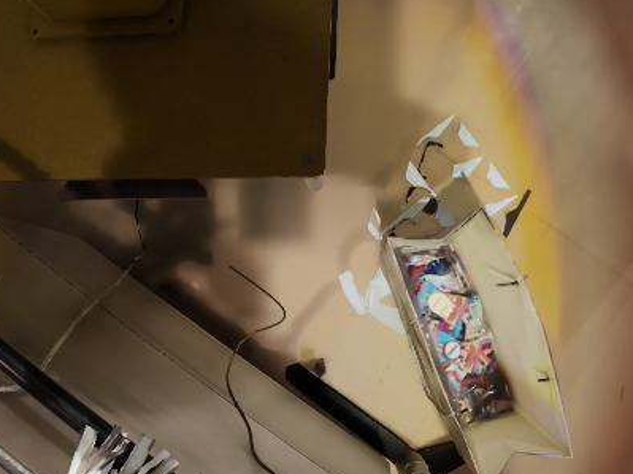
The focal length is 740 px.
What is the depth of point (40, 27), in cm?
72.7
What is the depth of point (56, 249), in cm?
77.5
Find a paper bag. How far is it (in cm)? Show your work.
Location: (525, 370)
Opposite edges: (441, 229), (515, 453)
Size in the image = sqrt((515 - 441)^2 + (453 - 229)^2) = 236 px
True size: about 24.2 cm
Depth = focal length * true size / size in the image = 740 * 24.2 / 236 = 75.9 cm
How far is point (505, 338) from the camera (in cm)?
87.9
